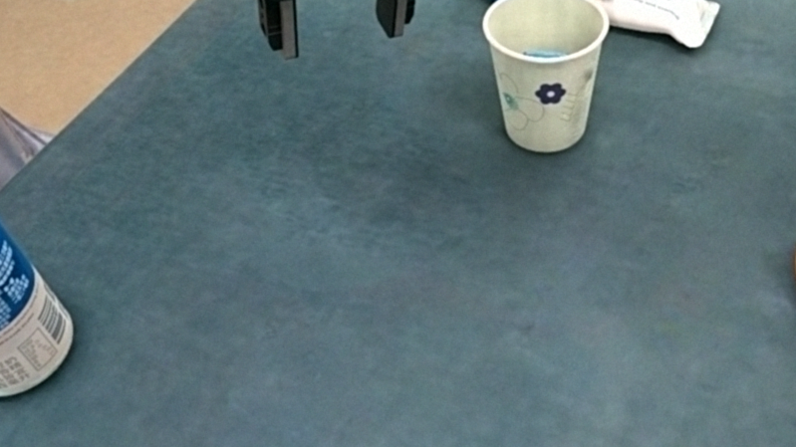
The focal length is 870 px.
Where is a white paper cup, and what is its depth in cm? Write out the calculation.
Location: (556, 87)
Endpoints: (492, 56), (594, 80)
Span in the image = √((594 − 492)² + (80 − 56)²) = 105 px
Physical span ≈ 6.4 cm
Distance from the camera = focal length × physical span / span in the image = 870 × 6.4 / 105 = 53.0 cm
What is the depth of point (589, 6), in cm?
52.9
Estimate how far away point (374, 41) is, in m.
0.65
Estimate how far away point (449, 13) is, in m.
0.67
